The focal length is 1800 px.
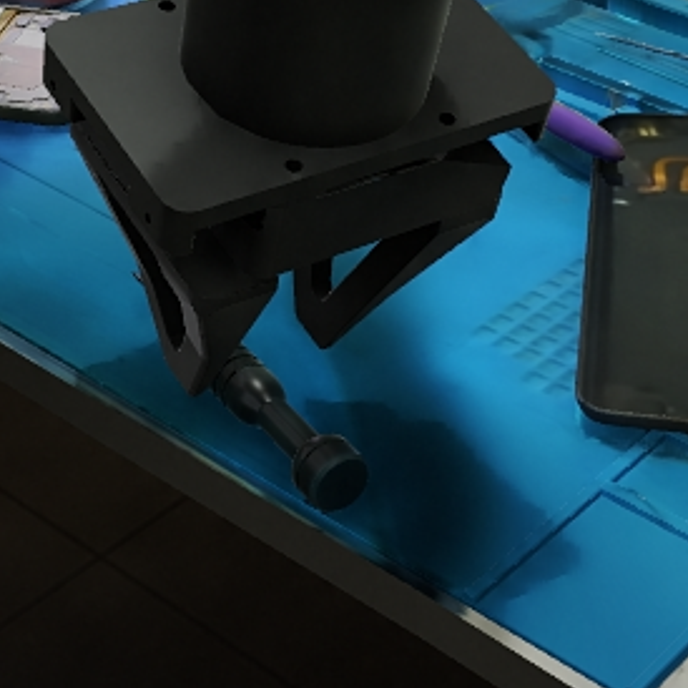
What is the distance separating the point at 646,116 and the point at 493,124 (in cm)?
21.5

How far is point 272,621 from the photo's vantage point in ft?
4.614

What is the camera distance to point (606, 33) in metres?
0.679

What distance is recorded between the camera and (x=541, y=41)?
2.209ft

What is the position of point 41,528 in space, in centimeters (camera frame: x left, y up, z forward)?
(25.1, -15.3, 148.8)

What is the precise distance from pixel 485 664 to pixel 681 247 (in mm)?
170

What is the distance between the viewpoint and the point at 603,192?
1.893 feet

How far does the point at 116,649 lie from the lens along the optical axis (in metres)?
1.380

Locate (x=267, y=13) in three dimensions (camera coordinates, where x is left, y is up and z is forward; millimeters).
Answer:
(15, 67, 360)

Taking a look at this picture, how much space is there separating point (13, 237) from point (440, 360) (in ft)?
0.475

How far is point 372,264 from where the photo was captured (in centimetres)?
44.7

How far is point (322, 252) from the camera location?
1.312ft

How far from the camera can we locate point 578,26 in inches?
26.92
